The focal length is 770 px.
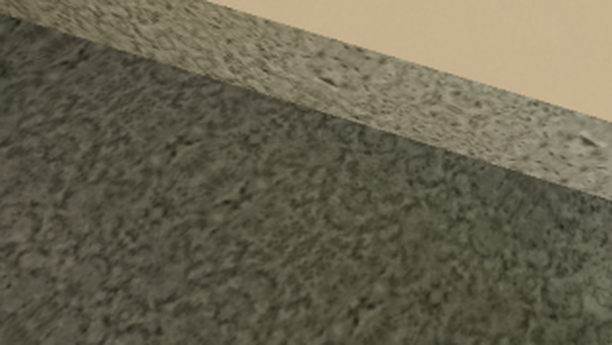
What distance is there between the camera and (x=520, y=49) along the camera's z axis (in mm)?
111

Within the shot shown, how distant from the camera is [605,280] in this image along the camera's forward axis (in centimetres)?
70.1

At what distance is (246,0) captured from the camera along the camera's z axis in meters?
0.13

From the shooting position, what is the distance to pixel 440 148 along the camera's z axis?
2.545 ft

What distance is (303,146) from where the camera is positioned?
0.79m

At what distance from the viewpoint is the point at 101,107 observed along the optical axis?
828 millimetres

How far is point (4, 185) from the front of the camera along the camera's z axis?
0.80 metres

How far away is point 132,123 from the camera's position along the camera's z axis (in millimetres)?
817

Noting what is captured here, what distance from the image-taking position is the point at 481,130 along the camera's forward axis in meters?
0.72
